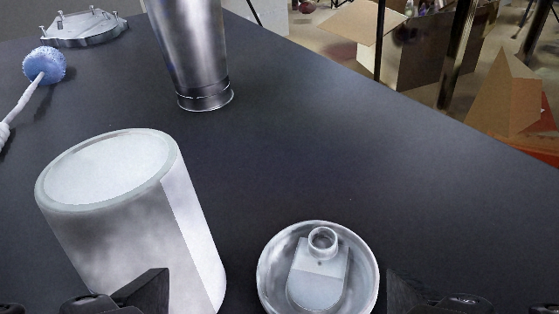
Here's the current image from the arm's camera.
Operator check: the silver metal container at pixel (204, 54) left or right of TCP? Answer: left
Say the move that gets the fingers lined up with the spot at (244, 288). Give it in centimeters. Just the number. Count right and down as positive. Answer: [-3, 4]
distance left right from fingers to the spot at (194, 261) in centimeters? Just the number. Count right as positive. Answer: -5
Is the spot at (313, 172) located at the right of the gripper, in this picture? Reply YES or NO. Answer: YES
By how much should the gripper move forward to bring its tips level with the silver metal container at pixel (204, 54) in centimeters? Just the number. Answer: 26
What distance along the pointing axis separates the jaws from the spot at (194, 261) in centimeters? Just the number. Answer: 6
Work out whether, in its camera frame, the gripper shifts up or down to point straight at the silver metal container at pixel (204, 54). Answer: up
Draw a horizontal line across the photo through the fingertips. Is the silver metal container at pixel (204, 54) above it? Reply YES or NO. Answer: YES
